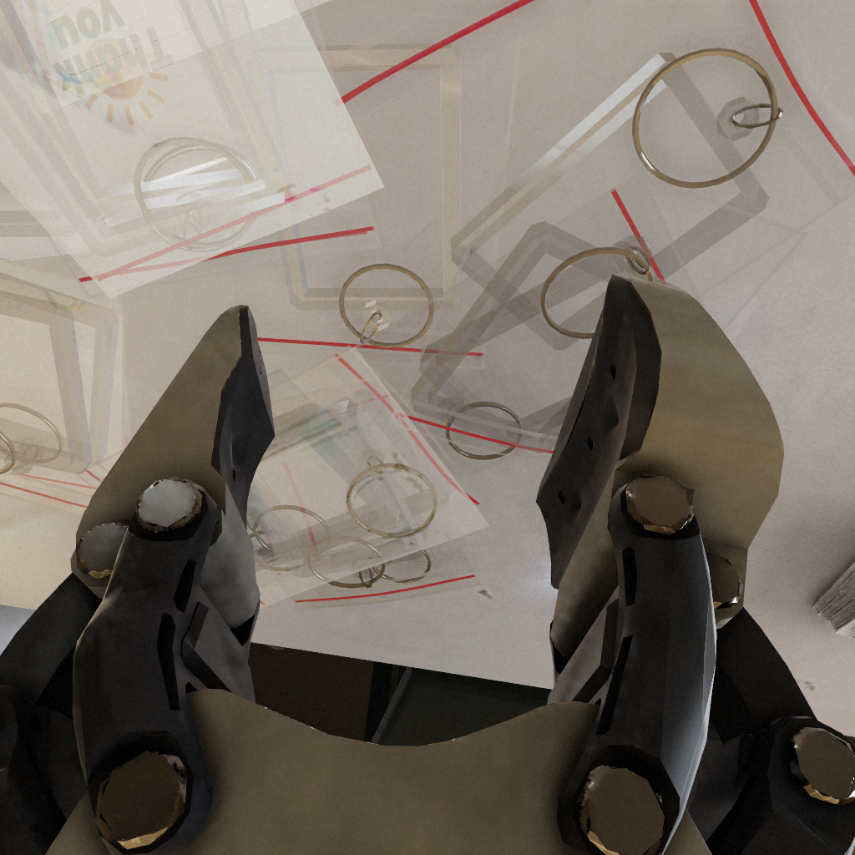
fingertips → point [850, 584]: 21 centimetres
